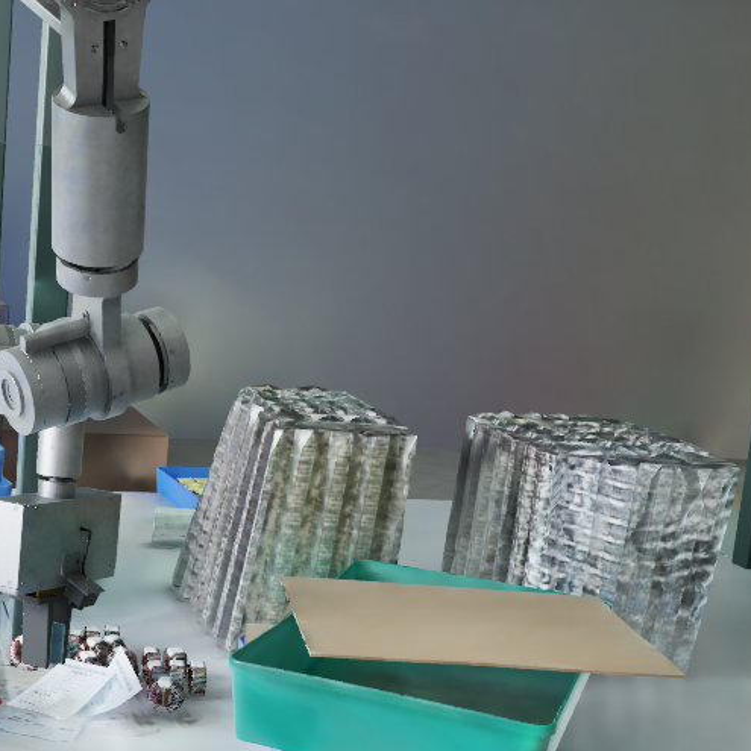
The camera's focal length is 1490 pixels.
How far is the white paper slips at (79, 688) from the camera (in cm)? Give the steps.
True span ≈ 10.5 cm
Endpoints: (36, 711), (129, 663)
Span in the image = √((129 − 36)² + (711 − 663)²) = 105 px
Distance from the camera = focal length × true span ÷ span in the image = 1490 × 10.5 ÷ 105 = 149.0 cm
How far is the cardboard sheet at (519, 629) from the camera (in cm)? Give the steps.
True span ≈ 34.9 cm
Endpoints: (294, 615), (642, 637)
Span in the image = √((642 − 294)² + (637 − 615)²) = 349 px
Distance from the camera = focal length × true span ÷ span in the image = 1490 × 34.9 ÷ 349 = 149.0 cm
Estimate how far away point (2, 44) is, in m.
1.880
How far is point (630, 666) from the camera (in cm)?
137.5
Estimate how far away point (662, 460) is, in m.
1.721
